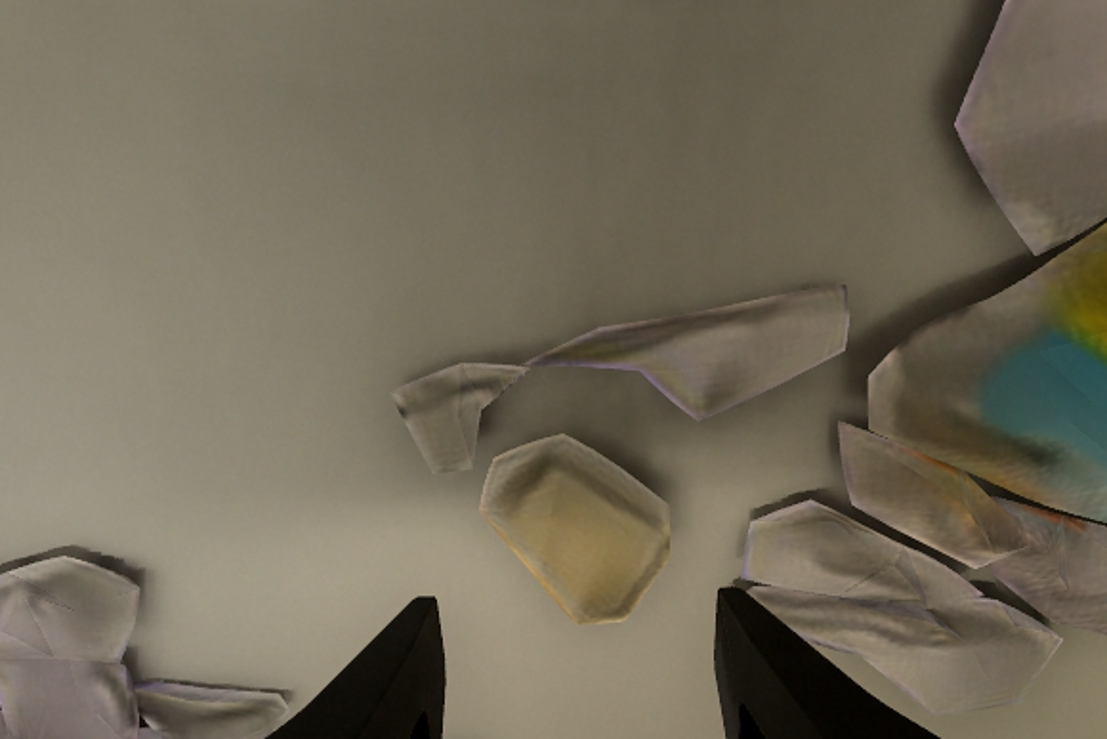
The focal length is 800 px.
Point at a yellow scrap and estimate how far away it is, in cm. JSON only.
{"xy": [535, 510], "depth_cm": 12.8}
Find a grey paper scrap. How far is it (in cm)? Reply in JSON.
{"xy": [443, 424], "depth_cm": 12.2}
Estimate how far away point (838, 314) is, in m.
0.11
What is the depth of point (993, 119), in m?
0.10
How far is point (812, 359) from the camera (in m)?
0.12
